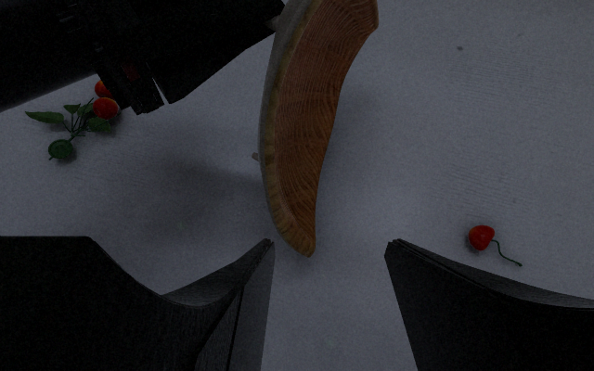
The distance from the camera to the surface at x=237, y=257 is 32.6 centimeters.
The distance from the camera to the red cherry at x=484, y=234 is 30.3 centimeters.
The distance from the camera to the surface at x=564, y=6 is 40.1 centimeters.
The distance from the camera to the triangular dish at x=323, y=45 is 27.8 centimeters.
